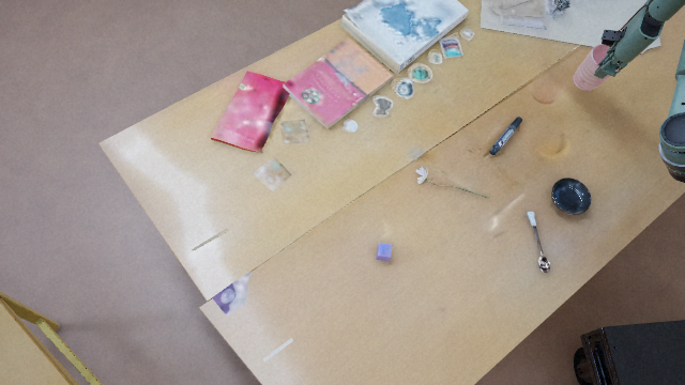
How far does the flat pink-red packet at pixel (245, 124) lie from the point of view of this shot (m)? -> 1.25 m
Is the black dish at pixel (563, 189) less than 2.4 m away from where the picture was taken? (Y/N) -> Y
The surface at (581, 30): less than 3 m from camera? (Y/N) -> Y
